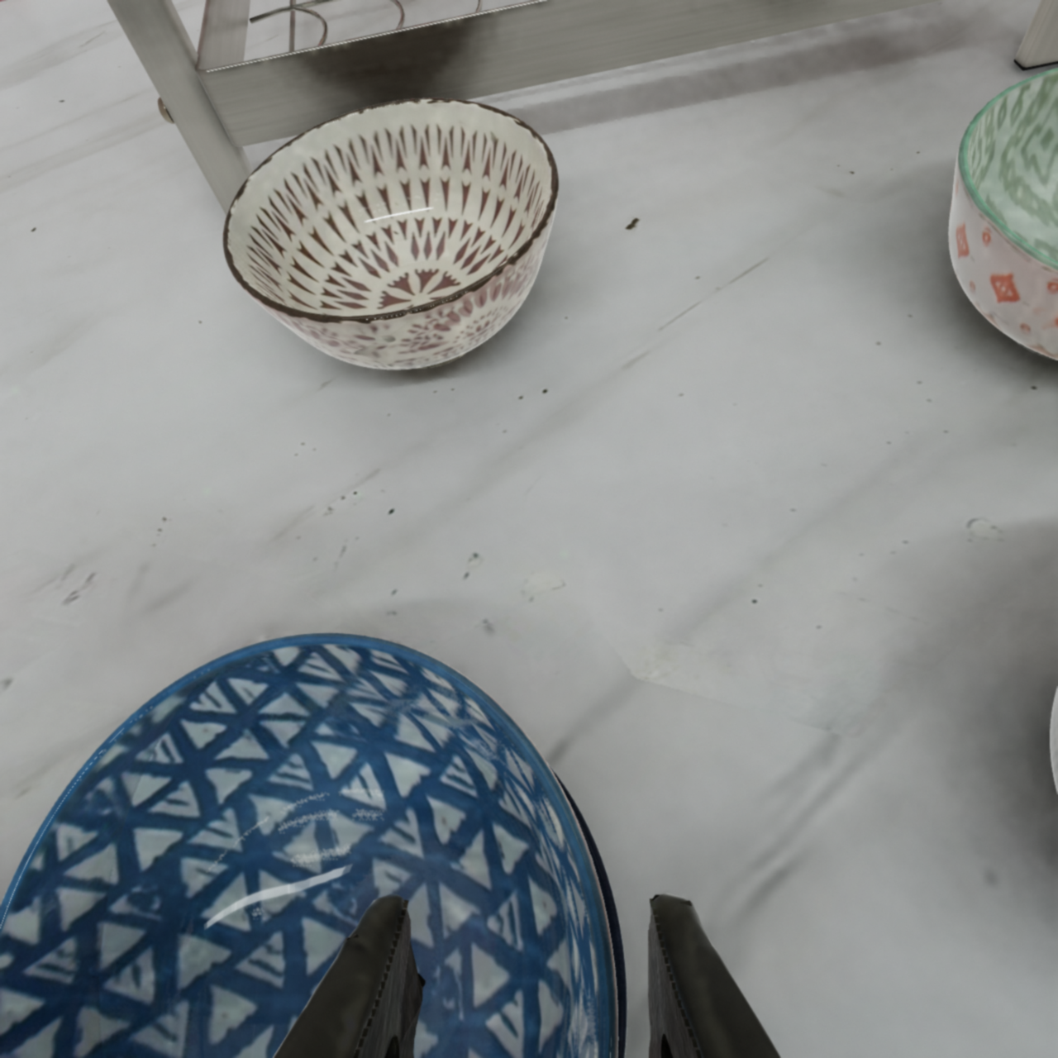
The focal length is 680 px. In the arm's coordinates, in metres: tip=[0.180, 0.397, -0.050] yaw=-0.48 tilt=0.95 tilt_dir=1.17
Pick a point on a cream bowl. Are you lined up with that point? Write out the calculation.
Cream bowl: pixel (434, 226)
Where the gripper would land if lowered vertically: (556, 922)
Error right in the image ~ -0.047 m
Error up in the image ~ 0.246 m
Image right, in the arm's axes = (cos(yaw), sin(yaw)) = (cos(-0.48), sin(-0.48)) = (0.887, -0.462)
Image up, in the arm's axes = (-sin(yaw), cos(yaw)) = (0.462, 0.887)
Move = error right * image right + error up * image up = -0.047 * (0.887, -0.462) + 0.246 * (0.462, 0.887) = (0.072, 0.240) m
Goal = tip + move = (0.180, 0.397) + (0.072, 0.240) = (0.252, 0.637) m
Length of the move = sqrt(0.072**2 + 0.240**2) = 0.251 m
Lined up (within 0.02 m)? 0.251 >= 0.02, so no
